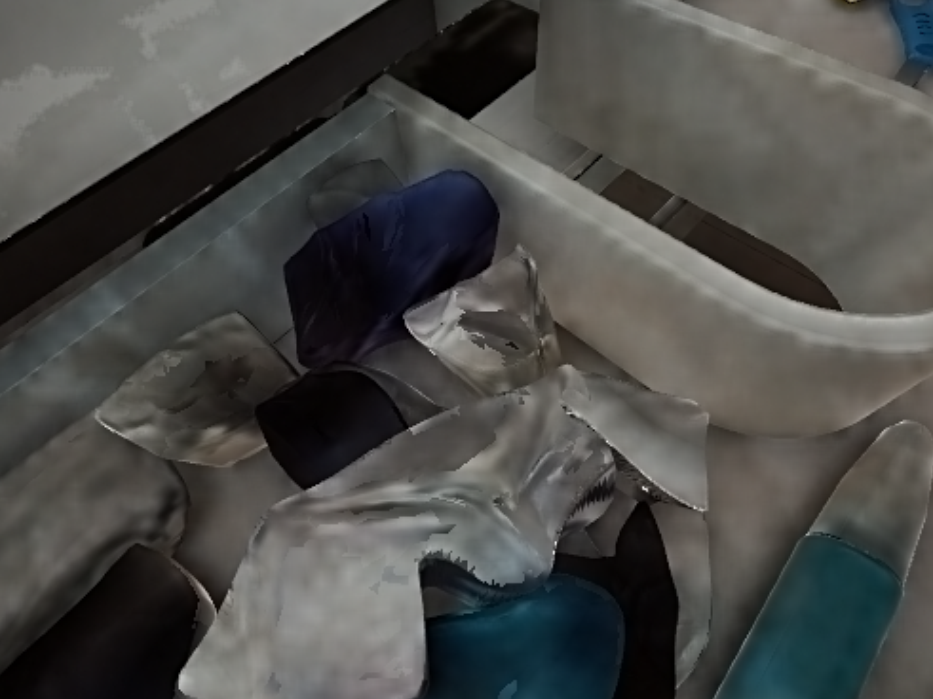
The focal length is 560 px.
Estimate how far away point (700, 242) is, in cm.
101.0
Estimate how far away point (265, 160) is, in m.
0.517
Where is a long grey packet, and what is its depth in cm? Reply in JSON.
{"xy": [71, 506], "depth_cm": 16.8}
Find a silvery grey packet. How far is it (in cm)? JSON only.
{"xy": [198, 418], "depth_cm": 17.5}
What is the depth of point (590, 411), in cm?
15.1
